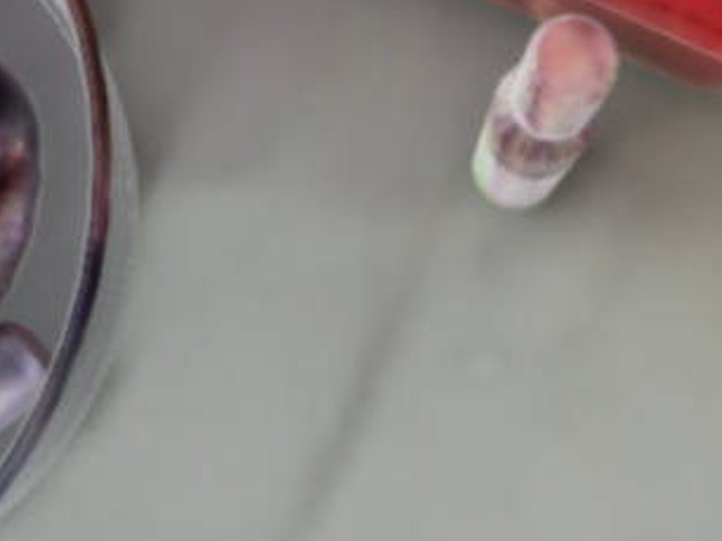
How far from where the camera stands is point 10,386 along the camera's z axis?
8.03 inches

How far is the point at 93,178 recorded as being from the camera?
6.70 inches

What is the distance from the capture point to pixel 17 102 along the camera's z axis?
0.206 metres

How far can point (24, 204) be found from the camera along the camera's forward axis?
0.678ft

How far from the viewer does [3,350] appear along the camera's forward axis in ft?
0.672

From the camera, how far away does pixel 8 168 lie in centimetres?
20.2

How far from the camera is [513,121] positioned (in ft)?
0.570

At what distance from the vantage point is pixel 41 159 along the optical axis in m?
0.212
